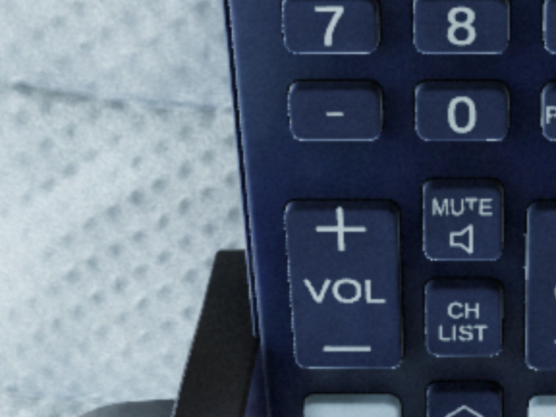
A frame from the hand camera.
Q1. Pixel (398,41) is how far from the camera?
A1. 5.4 in.

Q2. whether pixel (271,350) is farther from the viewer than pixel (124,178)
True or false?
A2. False.

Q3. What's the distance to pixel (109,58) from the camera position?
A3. 8.2 in.

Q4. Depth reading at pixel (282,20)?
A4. 5.4 in.

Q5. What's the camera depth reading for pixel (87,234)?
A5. 8.8 in.

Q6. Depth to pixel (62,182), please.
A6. 8.6 in.

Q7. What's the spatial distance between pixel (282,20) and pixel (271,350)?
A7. 1.5 in.

